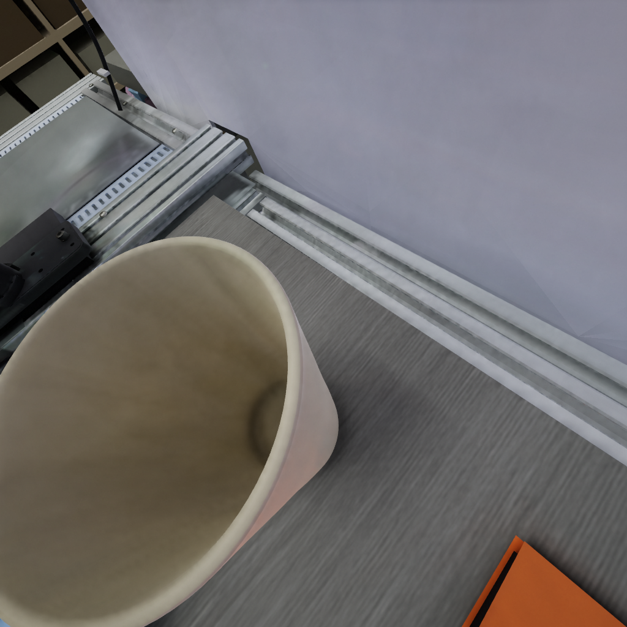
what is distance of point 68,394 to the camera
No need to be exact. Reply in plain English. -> The depth of point 68,394 is 0.09 m.
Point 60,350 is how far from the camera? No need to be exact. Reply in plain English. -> The photo places point 60,350 at a depth of 0.09 m.
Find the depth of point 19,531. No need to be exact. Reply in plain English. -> The distance from the camera to point 19,531 is 0.06 m.
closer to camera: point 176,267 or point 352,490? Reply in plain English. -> Between point 176,267 and point 352,490, the one closer to the camera is point 176,267.
